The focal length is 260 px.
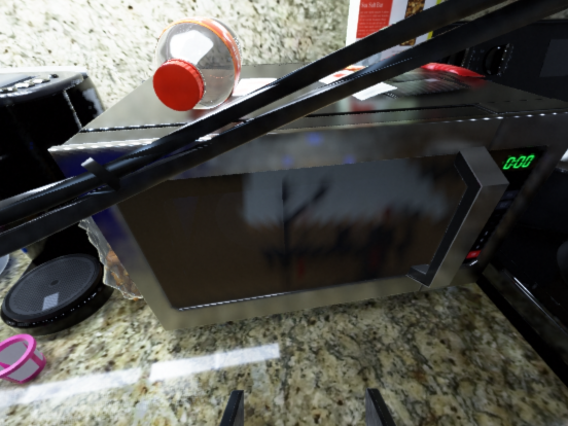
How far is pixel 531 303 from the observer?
342mm

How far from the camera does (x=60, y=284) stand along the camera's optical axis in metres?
0.410

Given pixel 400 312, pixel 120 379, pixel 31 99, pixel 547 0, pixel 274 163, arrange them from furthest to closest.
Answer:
pixel 400 312 → pixel 120 379 → pixel 31 99 → pixel 274 163 → pixel 547 0

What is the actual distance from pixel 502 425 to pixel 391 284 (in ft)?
0.606

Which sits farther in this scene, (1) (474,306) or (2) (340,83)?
(1) (474,306)

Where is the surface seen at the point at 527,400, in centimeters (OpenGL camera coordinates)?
(29.1, -22.3, -29.2)

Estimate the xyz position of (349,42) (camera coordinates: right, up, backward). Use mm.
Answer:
(110, 282, -425)

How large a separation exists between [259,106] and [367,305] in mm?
399

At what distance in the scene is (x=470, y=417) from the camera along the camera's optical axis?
0.283m

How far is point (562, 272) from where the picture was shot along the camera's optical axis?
1.220ft

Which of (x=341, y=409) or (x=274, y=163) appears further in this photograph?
(x=341, y=409)

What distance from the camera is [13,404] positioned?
320mm

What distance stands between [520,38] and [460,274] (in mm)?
523

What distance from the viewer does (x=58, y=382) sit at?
1.106 ft

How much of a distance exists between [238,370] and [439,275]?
0.280 meters

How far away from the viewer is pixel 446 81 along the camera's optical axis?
0.315 meters

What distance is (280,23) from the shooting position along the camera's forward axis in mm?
506

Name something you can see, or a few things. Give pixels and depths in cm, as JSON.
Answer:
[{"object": "pink reusable coffee pod", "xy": [3, 357], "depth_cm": 33.9}, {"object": "coffee maker drip tray", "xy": [43, 300], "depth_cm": 38.7}, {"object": "bottle", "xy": [214, 65], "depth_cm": 21.1}]
